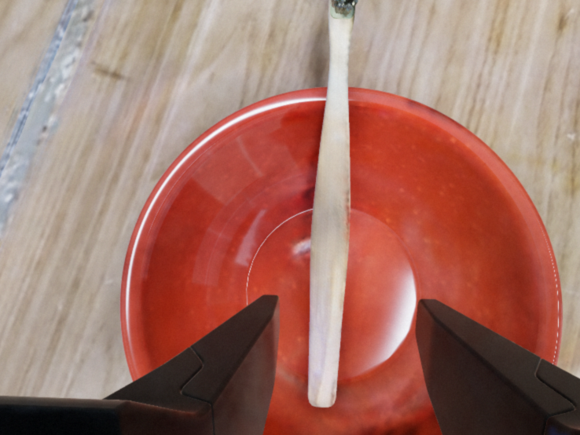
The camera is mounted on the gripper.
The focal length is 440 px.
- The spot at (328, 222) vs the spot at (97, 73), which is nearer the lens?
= spot at (328, 222)
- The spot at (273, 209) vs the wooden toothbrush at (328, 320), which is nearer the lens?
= wooden toothbrush at (328, 320)
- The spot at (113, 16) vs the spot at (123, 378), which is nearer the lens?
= spot at (123, 378)
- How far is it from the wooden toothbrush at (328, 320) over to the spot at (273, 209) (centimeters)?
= 6.2
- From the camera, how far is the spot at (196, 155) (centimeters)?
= 18.0
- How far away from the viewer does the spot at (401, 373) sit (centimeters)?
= 19.8
